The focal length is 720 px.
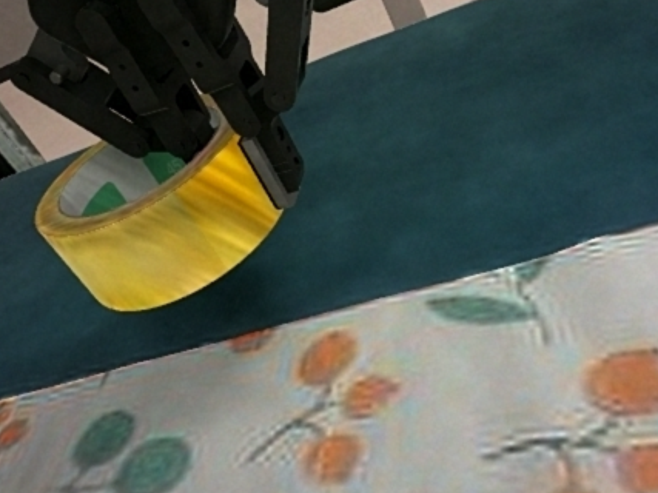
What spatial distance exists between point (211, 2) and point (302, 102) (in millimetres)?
262

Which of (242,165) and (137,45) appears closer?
(137,45)

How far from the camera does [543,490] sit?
0.219m

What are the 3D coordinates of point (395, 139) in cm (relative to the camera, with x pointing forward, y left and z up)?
(41.4, -3.9, 6.2)

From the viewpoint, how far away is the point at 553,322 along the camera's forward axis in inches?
10.37

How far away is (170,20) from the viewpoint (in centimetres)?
24.7

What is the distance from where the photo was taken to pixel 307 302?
33.8cm

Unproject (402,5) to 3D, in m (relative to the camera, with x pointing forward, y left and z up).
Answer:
(1.208, -0.127, 0.413)

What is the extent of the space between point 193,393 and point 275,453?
2.49 inches

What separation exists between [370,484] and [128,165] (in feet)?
0.628

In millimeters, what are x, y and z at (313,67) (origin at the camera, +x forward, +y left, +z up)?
(550, 12, 138)

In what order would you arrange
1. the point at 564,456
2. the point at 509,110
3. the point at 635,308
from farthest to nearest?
the point at 509,110
the point at 635,308
the point at 564,456

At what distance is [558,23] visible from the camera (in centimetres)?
43.1

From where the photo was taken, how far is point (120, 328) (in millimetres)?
393

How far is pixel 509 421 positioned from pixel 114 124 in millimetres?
187

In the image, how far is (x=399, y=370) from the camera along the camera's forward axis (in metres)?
0.281

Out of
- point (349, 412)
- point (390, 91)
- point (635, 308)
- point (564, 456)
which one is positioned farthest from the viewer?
point (390, 91)

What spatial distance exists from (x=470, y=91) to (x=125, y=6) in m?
0.224

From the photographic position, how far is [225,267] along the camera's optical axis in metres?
0.293

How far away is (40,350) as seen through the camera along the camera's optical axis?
41.3cm

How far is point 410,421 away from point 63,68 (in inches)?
7.38

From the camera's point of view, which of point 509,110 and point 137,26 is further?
point 509,110

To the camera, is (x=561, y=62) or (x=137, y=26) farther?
(x=561, y=62)
